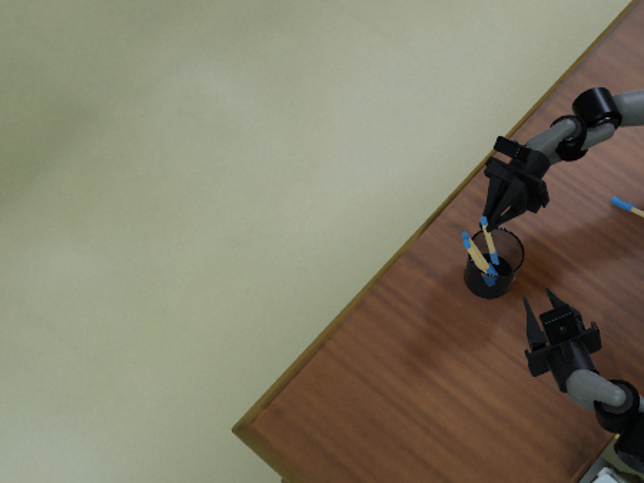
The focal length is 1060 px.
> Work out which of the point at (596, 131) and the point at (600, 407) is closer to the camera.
The point at (600, 407)
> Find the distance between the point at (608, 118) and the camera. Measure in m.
Roughly 1.63 m
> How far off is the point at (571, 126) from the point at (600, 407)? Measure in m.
Roughly 0.48 m
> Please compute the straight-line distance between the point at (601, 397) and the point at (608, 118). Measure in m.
Roughly 0.49 m
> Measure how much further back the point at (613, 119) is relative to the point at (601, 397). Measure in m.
Roughly 0.29 m
